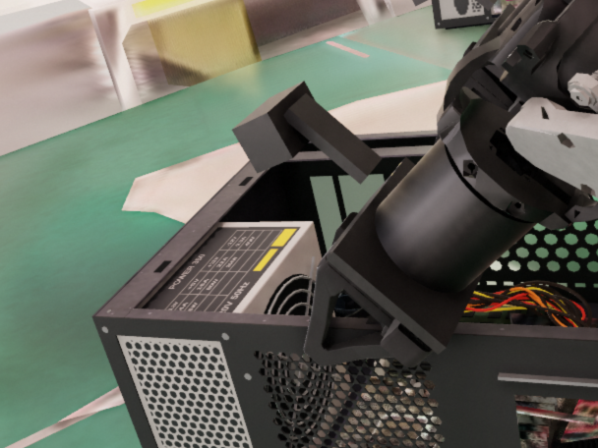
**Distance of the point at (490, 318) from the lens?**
The camera is 73.2 centimeters from the point at (490, 318).

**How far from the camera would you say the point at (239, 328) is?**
It's roughly 51.1 centimeters from the lens.

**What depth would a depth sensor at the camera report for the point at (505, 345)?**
About 44.7 centimeters.

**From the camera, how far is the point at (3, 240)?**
Somewhere near 120.1 centimeters.

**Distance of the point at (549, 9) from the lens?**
The depth is 34.9 centimeters.

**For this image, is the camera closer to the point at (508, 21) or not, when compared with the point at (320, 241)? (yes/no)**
yes

